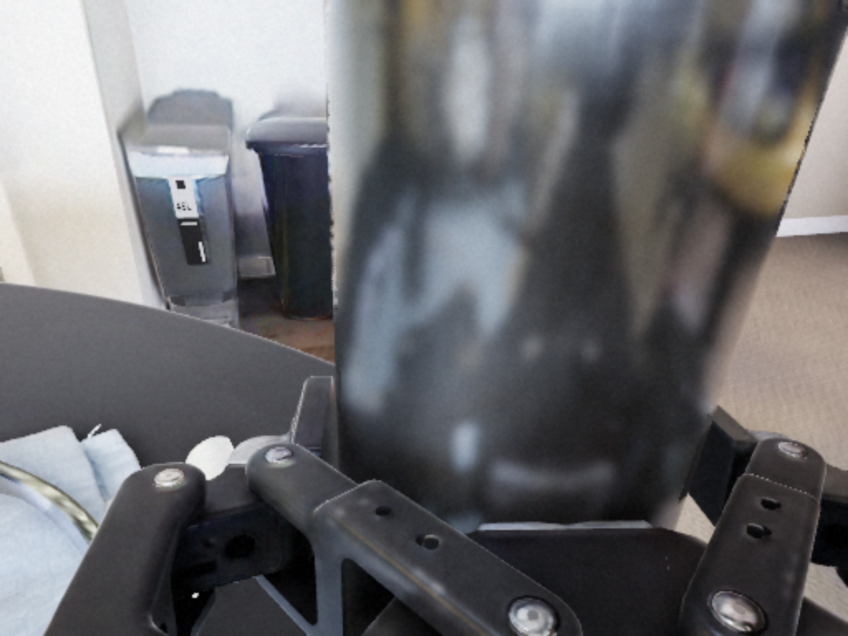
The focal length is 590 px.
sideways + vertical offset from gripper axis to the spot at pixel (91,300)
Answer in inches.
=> Shift 7.8 inches left and 1.0 inches down.
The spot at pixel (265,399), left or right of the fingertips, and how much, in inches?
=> Around 3.3 inches left.
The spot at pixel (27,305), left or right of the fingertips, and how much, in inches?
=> Around 9.0 inches left.
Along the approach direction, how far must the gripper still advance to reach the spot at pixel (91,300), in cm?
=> 18.0 centimeters.
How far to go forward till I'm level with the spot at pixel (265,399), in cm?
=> Something like 8.7 centimeters.
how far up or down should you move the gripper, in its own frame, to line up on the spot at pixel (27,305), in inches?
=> Move the gripper 1.0 inches down.
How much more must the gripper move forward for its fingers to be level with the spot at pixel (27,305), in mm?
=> Roughly 173 millimeters ahead of the tips.
